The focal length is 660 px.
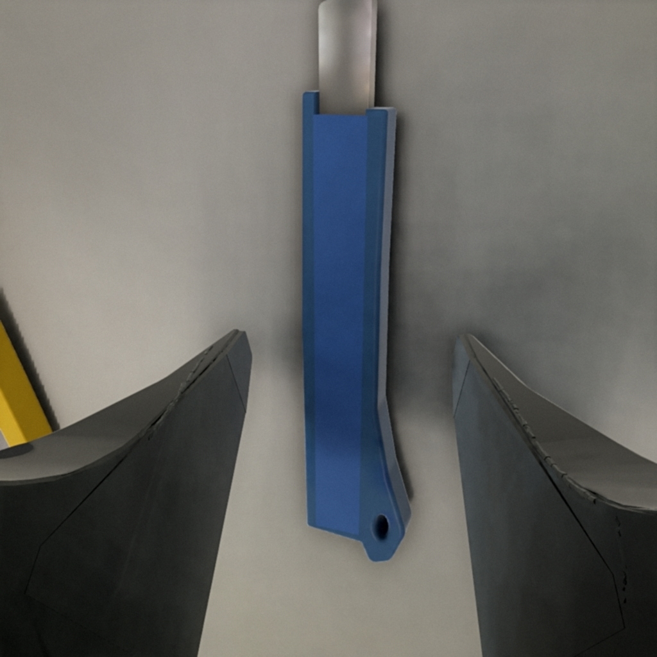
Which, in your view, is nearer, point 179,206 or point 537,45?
point 537,45

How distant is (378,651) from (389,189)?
13.9cm

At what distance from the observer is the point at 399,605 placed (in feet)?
0.622

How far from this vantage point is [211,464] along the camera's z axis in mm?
124

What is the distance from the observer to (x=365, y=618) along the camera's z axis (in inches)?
7.71

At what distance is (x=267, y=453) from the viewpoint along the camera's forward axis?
187 millimetres

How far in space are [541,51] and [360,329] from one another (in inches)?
2.63

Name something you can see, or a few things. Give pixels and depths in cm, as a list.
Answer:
- blue utility knife (355, 369): 15.2 cm

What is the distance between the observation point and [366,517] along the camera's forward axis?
0.542 feet

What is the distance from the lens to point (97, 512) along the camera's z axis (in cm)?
7.7

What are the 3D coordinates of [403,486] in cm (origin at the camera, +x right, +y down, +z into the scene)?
(1.9, 4.0, 16.7)

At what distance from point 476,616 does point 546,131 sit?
0.419 feet

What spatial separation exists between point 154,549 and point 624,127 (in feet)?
0.374

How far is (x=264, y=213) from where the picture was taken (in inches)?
6.36

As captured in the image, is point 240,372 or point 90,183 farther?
point 90,183

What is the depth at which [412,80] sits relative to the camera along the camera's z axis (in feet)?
0.457

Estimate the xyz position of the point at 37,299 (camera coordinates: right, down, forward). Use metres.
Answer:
(-0.086, -0.008, 0.196)
